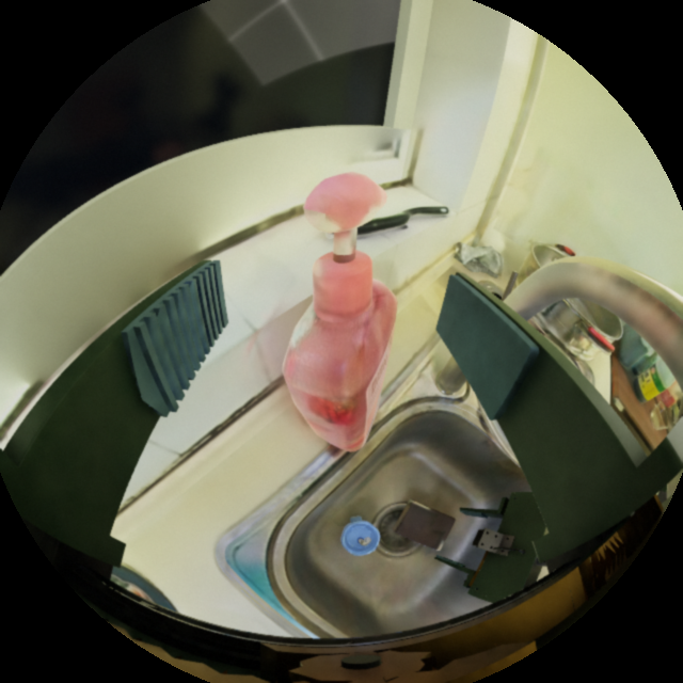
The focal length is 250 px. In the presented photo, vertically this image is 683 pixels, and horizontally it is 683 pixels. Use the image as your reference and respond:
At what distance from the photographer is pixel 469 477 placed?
1.227ft

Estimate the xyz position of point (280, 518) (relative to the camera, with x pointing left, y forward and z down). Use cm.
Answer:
(7.0, 23.3, 20.1)

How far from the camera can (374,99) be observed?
0.255 m

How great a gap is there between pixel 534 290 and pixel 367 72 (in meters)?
0.362

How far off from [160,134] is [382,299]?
0.250 metres

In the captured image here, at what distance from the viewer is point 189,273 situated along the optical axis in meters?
0.062

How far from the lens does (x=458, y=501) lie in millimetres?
379

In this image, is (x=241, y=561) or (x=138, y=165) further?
(x=241, y=561)

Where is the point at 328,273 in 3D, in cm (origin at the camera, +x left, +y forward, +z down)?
(0.7, 12.3, -3.4)

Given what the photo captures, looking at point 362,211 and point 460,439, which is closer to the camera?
point 362,211

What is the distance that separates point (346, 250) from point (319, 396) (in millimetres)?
86

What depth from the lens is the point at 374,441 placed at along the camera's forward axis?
0.308 m

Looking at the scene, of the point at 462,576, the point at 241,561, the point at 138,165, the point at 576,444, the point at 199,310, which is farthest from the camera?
the point at 462,576

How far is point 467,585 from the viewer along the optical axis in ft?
0.600

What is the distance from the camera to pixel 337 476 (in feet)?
0.913

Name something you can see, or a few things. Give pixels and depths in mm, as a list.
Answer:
- dark utensil (382, 222): 277 mm
- blue lid (358, 533): 330 mm
- brown block (438, 523): 337 mm
- faucet (566, 272): 122 mm
- pink soap pump bottle (330, 388): 147 mm

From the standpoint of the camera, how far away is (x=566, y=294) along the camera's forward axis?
0.434 feet

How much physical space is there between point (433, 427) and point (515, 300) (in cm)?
24.9
